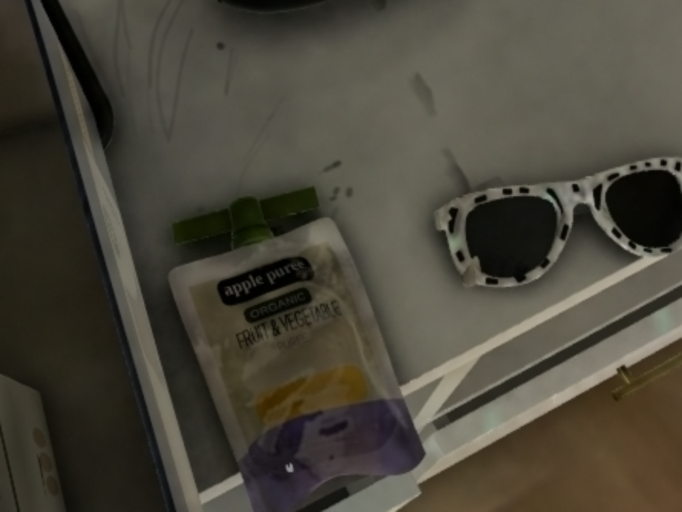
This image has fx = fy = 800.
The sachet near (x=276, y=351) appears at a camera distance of 32.0 centimeters.
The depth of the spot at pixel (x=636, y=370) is 95.4 centimeters.
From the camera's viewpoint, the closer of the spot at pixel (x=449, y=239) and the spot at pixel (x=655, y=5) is the spot at pixel (x=449, y=239).
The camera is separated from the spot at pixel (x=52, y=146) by 35.1 centimeters.
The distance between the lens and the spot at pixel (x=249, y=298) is 33.4 centimeters.
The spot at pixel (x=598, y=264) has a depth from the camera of 36.2 centimeters.
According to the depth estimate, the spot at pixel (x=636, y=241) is 35.7 centimeters from the camera.
